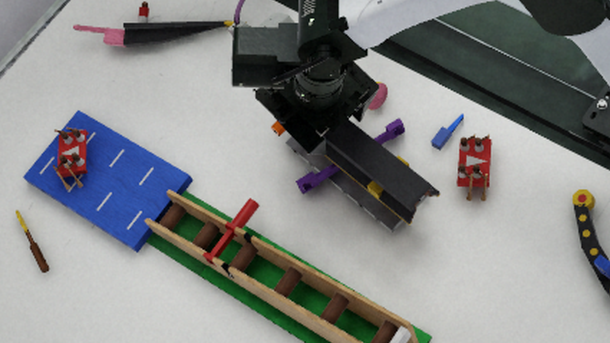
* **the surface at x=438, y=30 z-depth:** 152 centimeters
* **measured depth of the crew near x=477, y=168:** 136 centimeters
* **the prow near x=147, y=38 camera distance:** 159 centimeters
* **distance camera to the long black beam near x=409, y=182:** 132 centimeters
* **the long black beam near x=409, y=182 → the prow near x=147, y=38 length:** 49 centimeters
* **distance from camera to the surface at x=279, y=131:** 142 centimeters
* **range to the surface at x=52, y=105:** 160 centimeters
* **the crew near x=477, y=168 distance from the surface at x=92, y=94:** 59 centimeters
